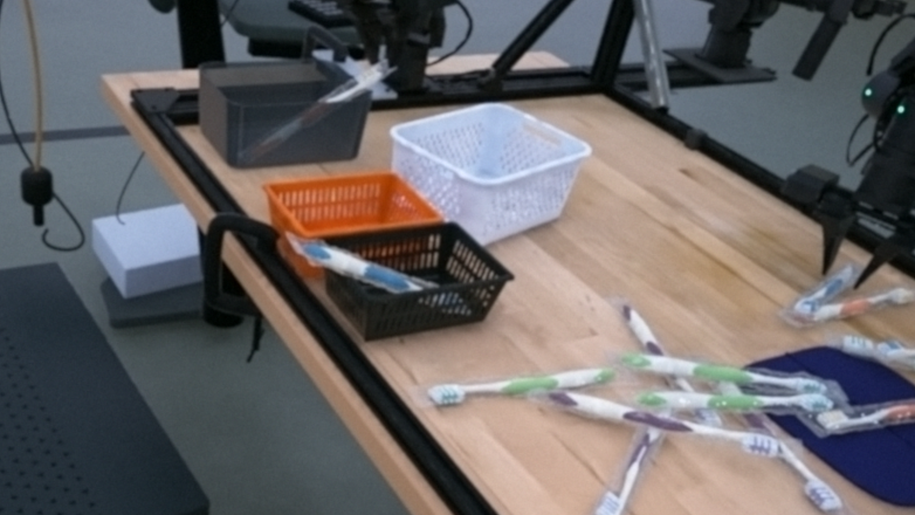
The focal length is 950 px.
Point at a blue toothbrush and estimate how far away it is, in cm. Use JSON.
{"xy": [825, 290], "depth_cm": 100.2}
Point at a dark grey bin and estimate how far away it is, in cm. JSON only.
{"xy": [260, 132], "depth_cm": 108.7}
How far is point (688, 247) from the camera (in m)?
1.10
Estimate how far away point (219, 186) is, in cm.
103.1
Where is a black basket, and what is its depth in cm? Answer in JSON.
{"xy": [405, 311], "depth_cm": 85.0}
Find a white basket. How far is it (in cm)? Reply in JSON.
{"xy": [481, 180], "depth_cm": 96.2}
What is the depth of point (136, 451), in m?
1.22
